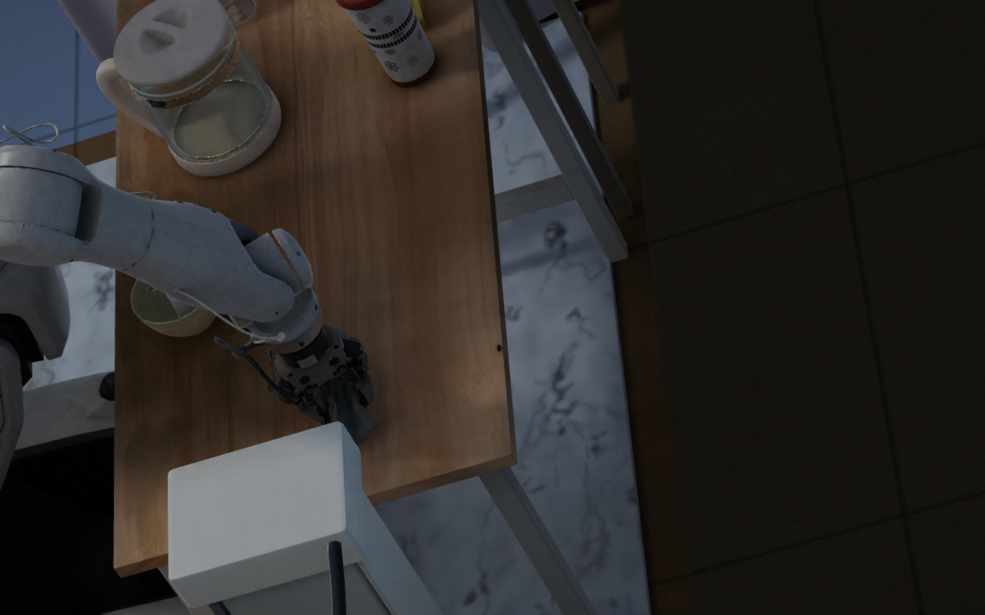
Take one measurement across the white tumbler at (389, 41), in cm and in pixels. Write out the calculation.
True size ≈ 6.6 cm
Edge pixels: (374, 52), (419, 22)
Size in the image = √((419 − 374)² + (52 − 22)²) = 54 px
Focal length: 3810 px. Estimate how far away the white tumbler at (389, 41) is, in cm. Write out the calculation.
Depth = focal length × true size ÷ size in the image = 3810 × 6.6 ÷ 54 = 465.7 cm
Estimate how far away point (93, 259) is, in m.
3.990
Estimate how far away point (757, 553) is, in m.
5.018
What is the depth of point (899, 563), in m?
4.926
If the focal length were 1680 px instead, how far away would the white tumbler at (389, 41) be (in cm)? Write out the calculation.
Depth = focal length × true size ÷ size in the image = 1680 × 6.6 ÷ 54 = 205.3 cm
